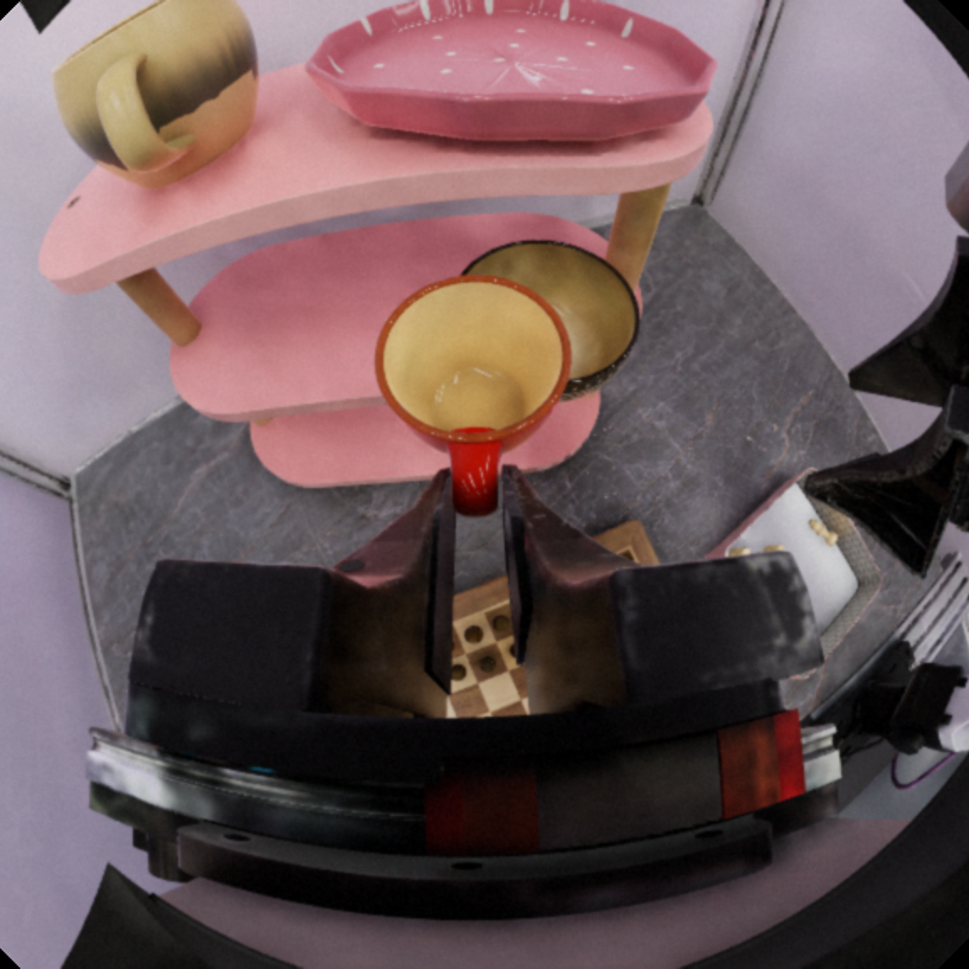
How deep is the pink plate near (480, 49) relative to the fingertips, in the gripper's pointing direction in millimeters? I'd say 203 mm.
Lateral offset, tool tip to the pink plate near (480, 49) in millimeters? 8 mm right to line up with the pink plate near (480, 49).
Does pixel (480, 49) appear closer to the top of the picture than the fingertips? Yes.
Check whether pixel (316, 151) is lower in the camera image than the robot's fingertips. No.
